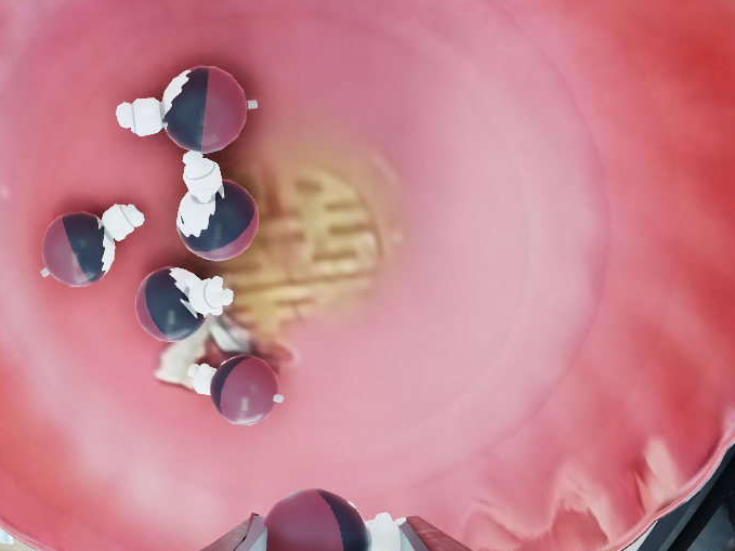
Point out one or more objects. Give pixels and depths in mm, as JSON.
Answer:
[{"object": "figurine", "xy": [314, 524], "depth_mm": 99}]

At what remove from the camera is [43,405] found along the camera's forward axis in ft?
0.595

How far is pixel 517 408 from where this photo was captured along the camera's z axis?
0.185 meters

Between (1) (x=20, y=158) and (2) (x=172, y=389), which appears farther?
(2) (x=172, y=389)

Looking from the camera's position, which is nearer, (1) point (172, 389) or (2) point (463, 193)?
(2) point (463, 193)

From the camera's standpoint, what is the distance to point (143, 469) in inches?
7.76

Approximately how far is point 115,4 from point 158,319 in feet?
0.266

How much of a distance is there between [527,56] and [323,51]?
48 mm

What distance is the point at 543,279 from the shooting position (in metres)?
0.168

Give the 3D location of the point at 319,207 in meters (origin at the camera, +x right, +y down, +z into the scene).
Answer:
(-0.012, -0.018, 0.160)

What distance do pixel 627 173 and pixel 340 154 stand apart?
7.1cm

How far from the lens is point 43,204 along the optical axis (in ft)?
0.518

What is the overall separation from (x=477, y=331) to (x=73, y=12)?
139 millimetres

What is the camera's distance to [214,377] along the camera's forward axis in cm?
17.3

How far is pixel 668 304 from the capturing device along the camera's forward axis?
5.85 inches

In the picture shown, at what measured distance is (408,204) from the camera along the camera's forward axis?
15.9 cm

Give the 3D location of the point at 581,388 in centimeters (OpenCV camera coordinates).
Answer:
(6.4, 3.3, 17.4)
